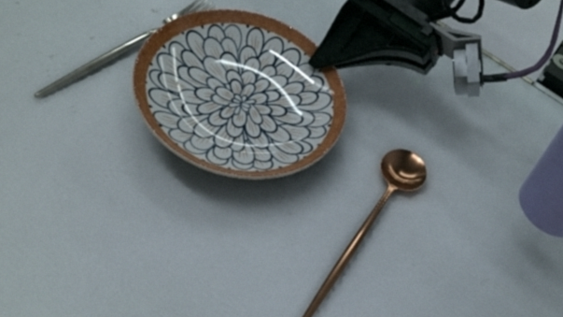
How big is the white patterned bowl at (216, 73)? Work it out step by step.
Actual span ≈ 19.8 cm
Opposite edges: (135, 59), (342, 128)
Apparent span = sqrt((342 - 135)^2 + (128 - 59)^2) = 218 px
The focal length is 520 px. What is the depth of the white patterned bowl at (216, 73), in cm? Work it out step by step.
Distance from the camera = focal length * actual span / apparent span = 520 * 19.8 / 218 = 47.2 cm
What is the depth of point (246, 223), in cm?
45.5
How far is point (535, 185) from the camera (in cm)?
44.4
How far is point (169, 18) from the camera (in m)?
0.583
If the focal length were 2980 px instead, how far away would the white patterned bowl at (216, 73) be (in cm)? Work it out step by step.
Distance from the camera = focal length * actual span / apparent span = 2980 * 19.8 / 218 = 270.7 cm
